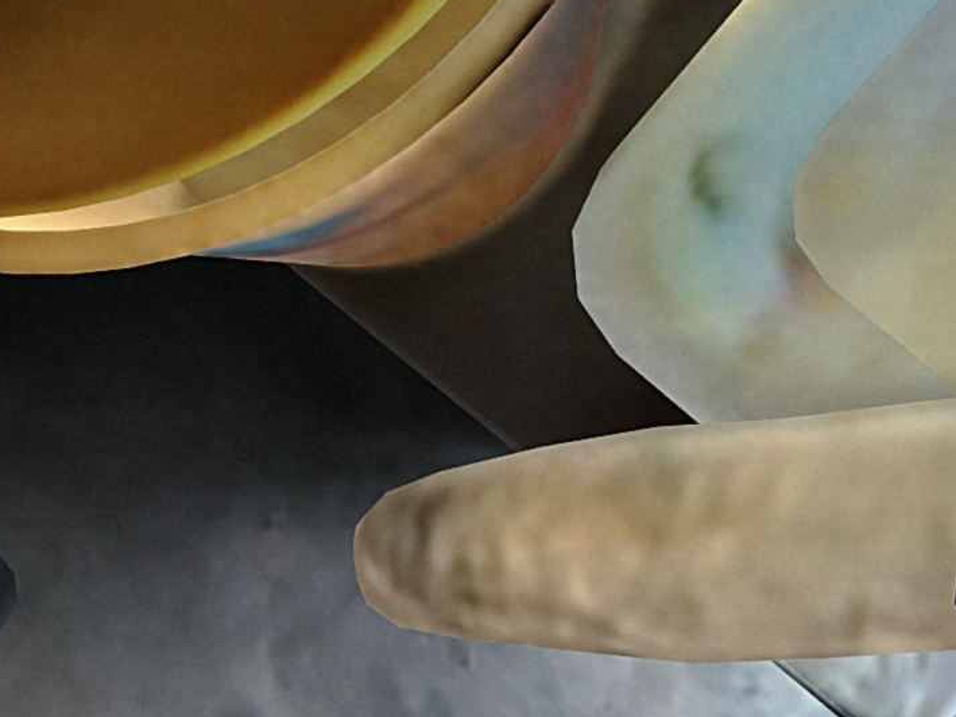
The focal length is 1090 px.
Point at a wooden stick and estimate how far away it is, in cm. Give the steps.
Position in the image: (608, 527)
Edges: (682, 425), (704, 662)
Size in pixels = √((704 − 682)² + (662 − 425)²) = 238 px
True size ≈ 4.9 cm
Depth = focal length × true size ÷ size in pixels = 1090 × 4.9 ÷ 238 = 22.4 cm
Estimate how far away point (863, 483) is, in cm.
21.0
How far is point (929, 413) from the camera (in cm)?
21.4
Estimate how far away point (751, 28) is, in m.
0.252
